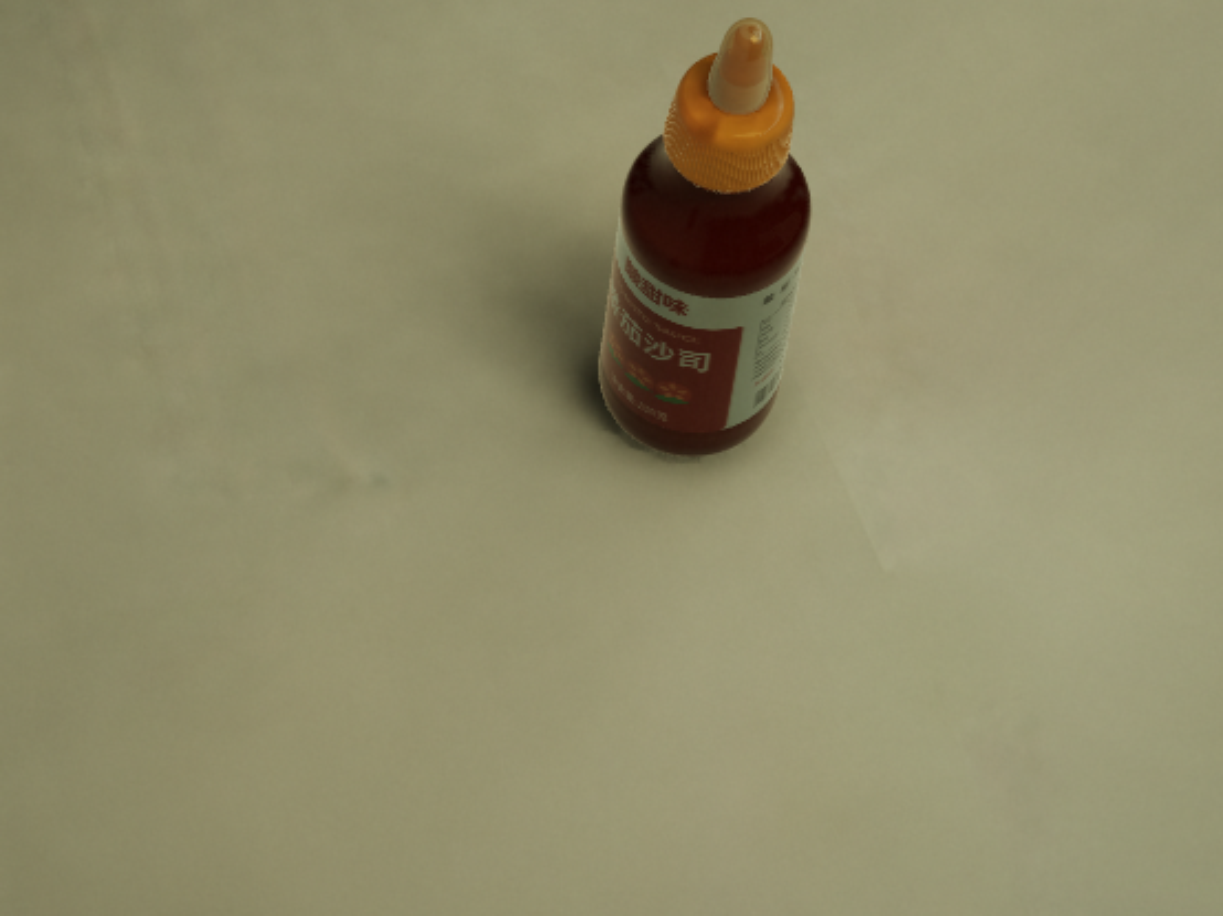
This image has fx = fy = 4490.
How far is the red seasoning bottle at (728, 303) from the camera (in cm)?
120.1
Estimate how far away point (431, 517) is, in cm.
122.2
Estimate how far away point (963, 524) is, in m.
1.24
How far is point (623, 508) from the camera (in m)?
1.23
